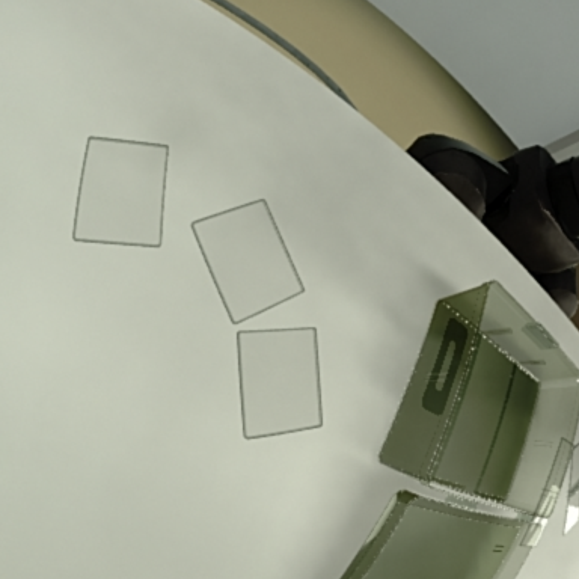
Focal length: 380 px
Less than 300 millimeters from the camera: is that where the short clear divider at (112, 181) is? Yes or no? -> Yes.
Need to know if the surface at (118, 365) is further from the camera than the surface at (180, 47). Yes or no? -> No.
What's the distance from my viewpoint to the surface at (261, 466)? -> 164 millimeters.
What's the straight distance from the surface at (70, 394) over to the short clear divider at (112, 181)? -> 94 millimeters.
